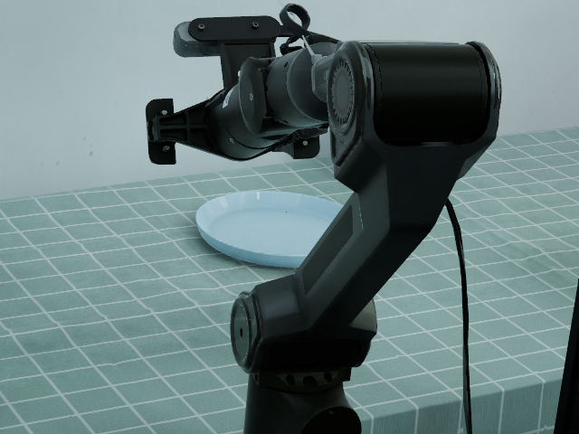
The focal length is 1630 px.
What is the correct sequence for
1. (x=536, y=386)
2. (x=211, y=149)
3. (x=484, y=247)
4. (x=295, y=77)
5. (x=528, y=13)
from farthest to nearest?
(x=528, y=13) > (x=484, y=247) > (x=536, y=386) > (x=211, y=149) > (x=295, y=77)

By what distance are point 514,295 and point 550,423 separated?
190mm

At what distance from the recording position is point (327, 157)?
200.8cm

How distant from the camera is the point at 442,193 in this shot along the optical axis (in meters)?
1.017

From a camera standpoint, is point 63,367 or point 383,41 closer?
point 383,41

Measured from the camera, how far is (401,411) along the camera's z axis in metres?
1.418

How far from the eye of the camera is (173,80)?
73.23 inches

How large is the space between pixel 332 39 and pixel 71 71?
1.613 ft

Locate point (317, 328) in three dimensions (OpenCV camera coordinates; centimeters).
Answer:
(2.1, 8.1, 117.6)

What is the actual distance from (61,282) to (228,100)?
376 millimetres

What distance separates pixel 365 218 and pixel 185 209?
79.2cm

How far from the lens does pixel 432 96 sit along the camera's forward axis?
98.9cm

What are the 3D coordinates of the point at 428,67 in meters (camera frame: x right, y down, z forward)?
(0.084, -0.091, 0.991)

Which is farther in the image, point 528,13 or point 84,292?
point 528,13

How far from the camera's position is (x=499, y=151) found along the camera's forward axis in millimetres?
2093

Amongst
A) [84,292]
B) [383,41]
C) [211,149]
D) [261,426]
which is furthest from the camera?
[84,292]

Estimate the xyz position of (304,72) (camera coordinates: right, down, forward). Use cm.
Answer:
(1.1, -10.2, 115.3)

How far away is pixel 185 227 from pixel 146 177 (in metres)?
0.144

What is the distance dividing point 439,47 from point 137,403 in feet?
1.690

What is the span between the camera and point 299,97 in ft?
3.793

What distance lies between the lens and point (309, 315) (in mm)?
1164

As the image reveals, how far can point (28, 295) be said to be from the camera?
1.573 metres

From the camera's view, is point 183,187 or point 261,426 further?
point 183,187
